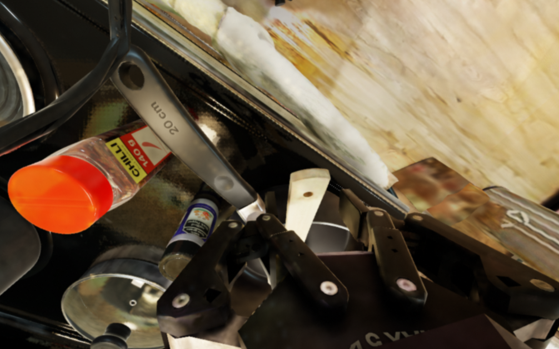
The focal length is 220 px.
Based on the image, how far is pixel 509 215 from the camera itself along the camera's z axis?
4.214 feet

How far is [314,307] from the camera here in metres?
0.07

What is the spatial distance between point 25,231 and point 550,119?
2.16m

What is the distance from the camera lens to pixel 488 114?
1.27 meters

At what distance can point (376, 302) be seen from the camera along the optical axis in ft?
0.25

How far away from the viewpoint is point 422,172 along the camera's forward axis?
1266 mm

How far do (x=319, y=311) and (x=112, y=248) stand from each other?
400 mm

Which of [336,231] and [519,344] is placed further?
[336,231]

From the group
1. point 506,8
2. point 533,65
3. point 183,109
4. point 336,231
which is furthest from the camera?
point 533,65

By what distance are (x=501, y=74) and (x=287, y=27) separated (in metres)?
1.12

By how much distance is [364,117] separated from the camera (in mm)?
1211

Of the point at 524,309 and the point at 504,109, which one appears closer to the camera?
the point at 524,309

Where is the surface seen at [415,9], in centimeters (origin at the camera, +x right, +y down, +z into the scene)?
(61.0, -74.7, 102.4)

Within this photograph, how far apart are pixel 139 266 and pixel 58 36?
0.32m

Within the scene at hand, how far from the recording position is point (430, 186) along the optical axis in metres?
1.17

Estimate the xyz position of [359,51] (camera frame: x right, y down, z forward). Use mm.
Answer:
(375, -592, 1073)

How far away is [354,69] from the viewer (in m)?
1.10
